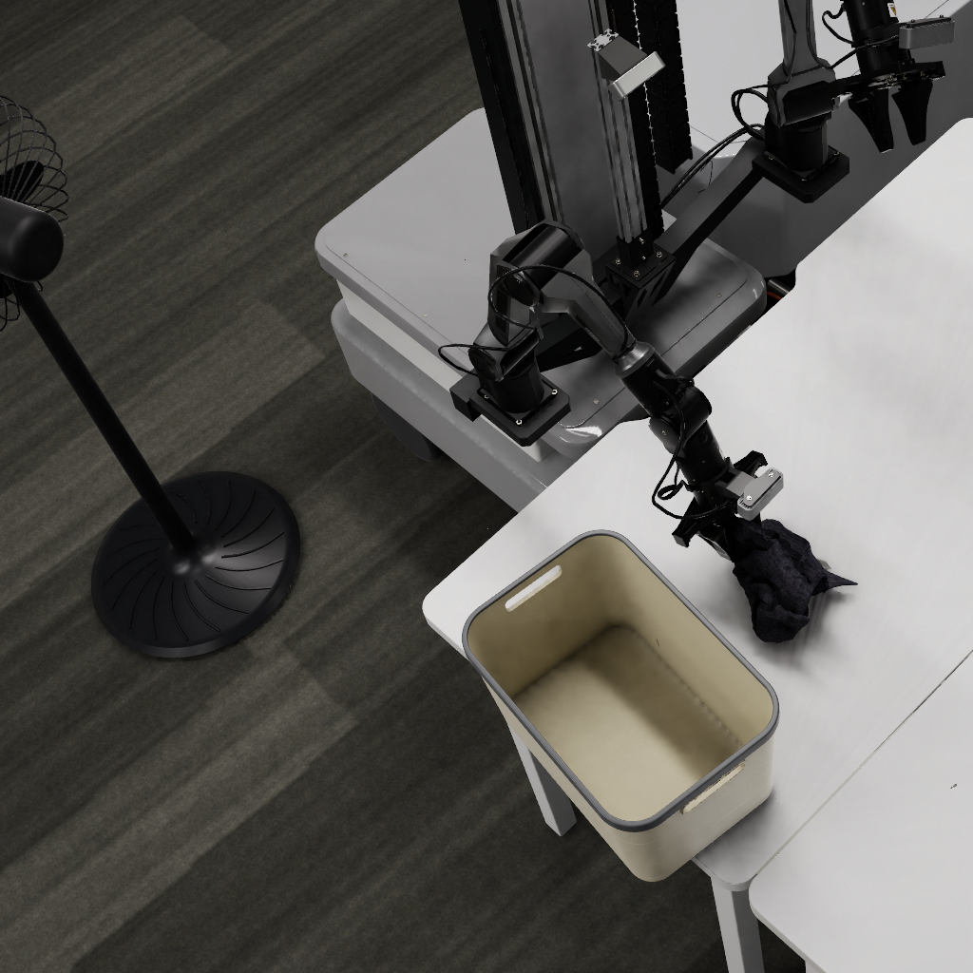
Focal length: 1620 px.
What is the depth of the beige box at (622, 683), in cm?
195.2
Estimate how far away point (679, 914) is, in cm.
269.8
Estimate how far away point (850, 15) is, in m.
1.95
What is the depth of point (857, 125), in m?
3.08
